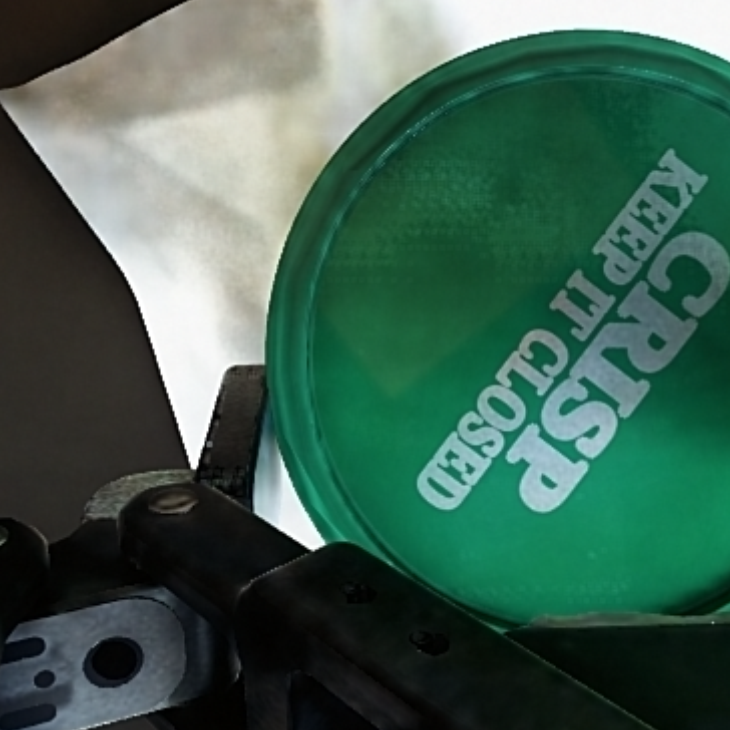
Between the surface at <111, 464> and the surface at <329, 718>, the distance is 12.3 cm.
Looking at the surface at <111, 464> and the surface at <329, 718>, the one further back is the surface at <111, 464>.
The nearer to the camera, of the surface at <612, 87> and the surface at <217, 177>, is the surface at <612, 87>.
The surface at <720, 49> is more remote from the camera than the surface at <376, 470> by 5.9 cm.
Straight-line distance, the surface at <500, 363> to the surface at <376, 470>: 2.2 cm.
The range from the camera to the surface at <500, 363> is 15.0 cm.
